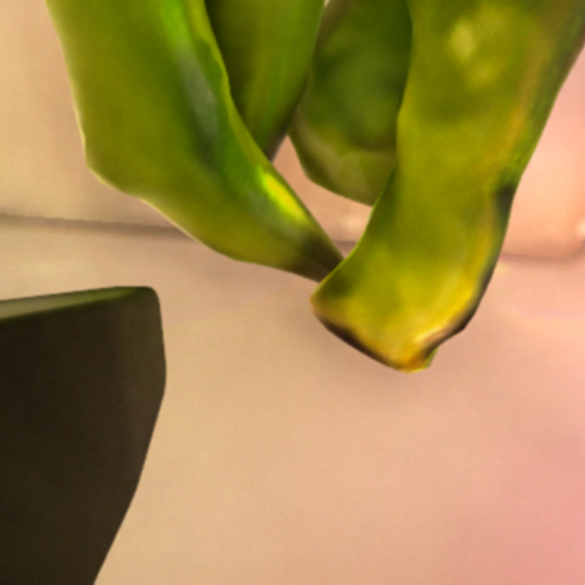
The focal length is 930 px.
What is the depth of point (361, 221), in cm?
27.6
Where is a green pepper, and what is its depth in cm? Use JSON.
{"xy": [175, 128], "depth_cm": 18.4}
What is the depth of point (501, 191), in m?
0.207
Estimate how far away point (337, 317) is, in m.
0.220
